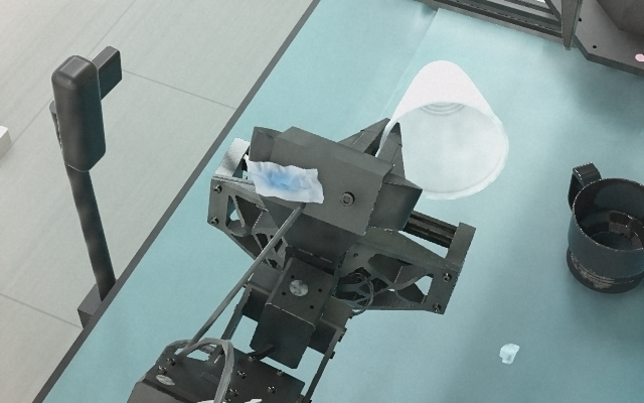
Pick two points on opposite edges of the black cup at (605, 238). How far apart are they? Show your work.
Physical size ≈ 9.1 cm
Edges: (605, 178), (605, 293)
Size in the image = 293 - 178 = 115 px
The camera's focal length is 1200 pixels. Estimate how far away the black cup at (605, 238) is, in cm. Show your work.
Depth = focal length × physical size / size in the image = 1200 × 9.1 / 115 = 95.0 cm
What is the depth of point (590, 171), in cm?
95.5
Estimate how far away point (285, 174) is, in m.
0.583
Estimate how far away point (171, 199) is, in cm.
197.5
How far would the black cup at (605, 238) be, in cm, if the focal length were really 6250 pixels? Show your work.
Depth = focal length × physical size / size in the image = 6250 × 9.1 / 115 = 494.6 cm
